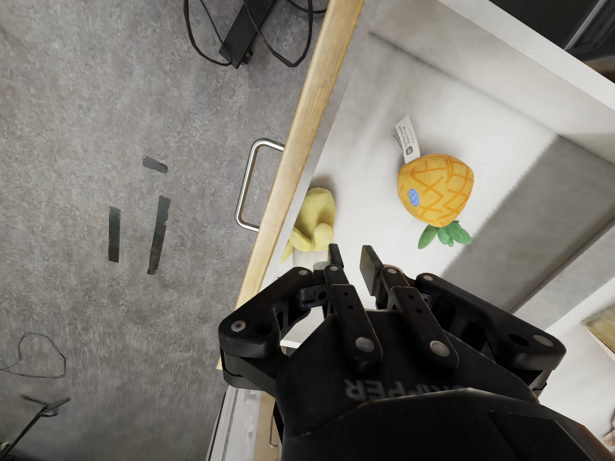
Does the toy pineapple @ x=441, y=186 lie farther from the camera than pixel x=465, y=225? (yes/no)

No.

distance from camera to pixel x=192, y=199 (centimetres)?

About 103.9 cm.

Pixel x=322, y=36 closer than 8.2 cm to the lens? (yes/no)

No.

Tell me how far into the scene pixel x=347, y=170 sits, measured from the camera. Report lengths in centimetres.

About 29.1 cm.

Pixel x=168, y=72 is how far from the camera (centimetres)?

About 80.5 cm.

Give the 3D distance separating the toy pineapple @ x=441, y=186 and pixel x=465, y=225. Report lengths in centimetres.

About 15.9 cm.

